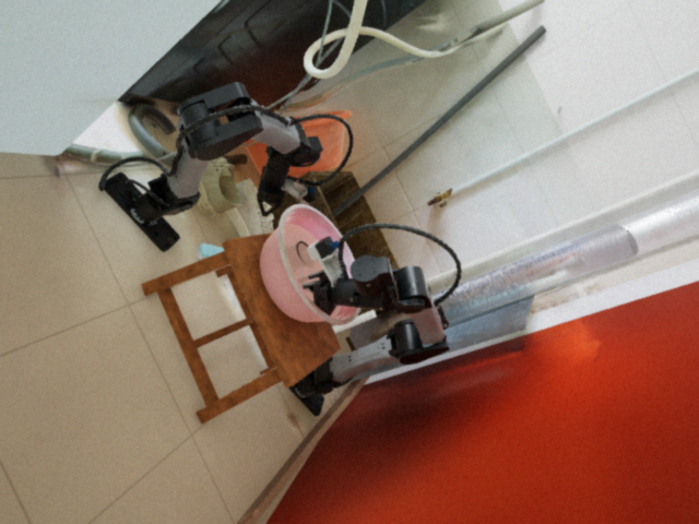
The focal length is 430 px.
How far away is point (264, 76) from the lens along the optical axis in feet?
4.141

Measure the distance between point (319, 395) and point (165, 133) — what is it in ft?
2.817

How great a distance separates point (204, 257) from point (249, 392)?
1.309 feet

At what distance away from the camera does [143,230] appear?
99.8 centimetres

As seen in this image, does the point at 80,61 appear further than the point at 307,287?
No

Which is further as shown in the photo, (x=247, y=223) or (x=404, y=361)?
(x=247, y=223)

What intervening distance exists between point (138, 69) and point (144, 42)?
0.067 metres

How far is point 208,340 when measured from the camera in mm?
965

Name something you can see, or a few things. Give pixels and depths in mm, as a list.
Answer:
- small wooden stool (272, 326): 840 mm
- white hose (358, 16): 696 mm

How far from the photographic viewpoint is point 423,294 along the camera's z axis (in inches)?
31.78

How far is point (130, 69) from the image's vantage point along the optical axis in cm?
72.5

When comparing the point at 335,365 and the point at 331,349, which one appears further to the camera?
the point at 335,365

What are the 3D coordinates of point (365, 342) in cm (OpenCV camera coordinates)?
(5.7, 28.8, 155.4)

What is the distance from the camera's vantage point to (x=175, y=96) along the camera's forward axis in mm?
1160

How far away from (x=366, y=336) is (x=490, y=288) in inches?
18.32

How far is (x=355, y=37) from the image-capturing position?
2.403ft

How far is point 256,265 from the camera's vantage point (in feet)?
2.865

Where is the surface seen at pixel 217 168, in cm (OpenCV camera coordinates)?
(-34.6, -24.6, 113.9)
